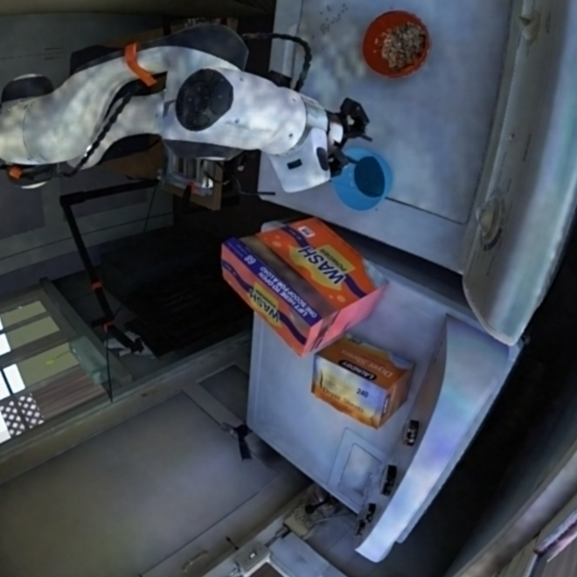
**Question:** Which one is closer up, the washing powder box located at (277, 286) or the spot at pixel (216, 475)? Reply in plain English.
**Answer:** Should be the washing powder box located at (277, 286).

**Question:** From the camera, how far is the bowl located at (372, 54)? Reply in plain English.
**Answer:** It's roughly 23.9 in from the lens.

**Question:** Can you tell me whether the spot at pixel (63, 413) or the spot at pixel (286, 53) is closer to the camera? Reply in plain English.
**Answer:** The spot at pixel (286, 53) sits closer.

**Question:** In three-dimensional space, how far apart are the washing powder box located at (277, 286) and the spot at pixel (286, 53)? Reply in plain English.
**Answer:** approx 21.3 in

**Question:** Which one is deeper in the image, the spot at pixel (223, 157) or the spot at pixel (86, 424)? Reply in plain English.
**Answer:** The spot at pixel (86, 424).

